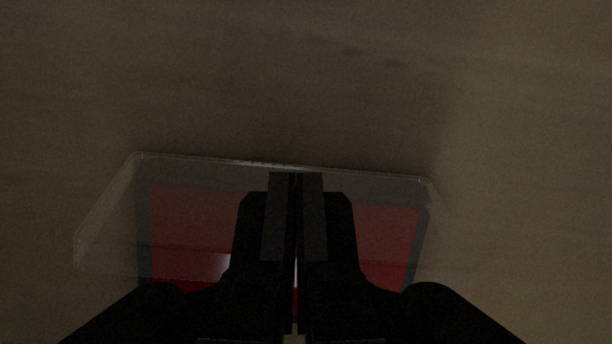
Measured from the camera, the point at (x=133, y=338) is 121 millimetres away.
The z-distance from the camera to the point at (x=335, y=19) is 247 millimetres.
The point at (x=376, y=316) has a depth from the camera of 133 millimetres.
Seen from the camera, the point at (x=505, y=206) lies at a depth of 295 millimetres.
